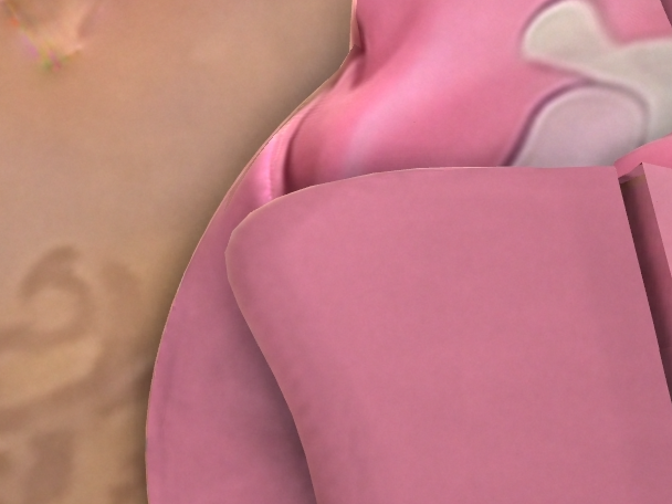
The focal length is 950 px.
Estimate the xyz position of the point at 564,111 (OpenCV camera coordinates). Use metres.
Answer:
(0.042, -0.026, 0.178)

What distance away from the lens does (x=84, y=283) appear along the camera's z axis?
199 mm

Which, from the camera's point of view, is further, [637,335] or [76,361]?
[76,361]

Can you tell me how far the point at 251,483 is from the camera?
17.7 cm

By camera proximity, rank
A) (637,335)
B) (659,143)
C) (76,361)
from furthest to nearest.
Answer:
(76,361), (659,143), (637,335)

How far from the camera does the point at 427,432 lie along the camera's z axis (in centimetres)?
14.3

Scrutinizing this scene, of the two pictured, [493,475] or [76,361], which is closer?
[493,475]

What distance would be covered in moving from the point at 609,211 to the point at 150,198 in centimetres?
10.4

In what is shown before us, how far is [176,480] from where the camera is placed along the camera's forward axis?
18.3 cm

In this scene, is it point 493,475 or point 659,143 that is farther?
point 659,143

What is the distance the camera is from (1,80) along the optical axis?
0.207 meters

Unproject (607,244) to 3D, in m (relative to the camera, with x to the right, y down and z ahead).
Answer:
(0.039, -0.001, 0.138)

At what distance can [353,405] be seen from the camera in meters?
0.147

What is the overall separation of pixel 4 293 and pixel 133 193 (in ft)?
0.111

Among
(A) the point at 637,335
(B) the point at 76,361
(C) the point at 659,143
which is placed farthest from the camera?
(B) the point at 76,361

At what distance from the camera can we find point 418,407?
0.143 meters

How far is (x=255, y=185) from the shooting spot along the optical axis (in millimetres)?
185

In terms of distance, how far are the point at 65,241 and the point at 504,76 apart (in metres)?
0.097

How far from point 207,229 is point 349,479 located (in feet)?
0.230

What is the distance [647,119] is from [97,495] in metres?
0.131

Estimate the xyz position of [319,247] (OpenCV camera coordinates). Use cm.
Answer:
(-0.3, -0.1, 15.0)

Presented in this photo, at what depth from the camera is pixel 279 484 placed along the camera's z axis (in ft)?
0.573
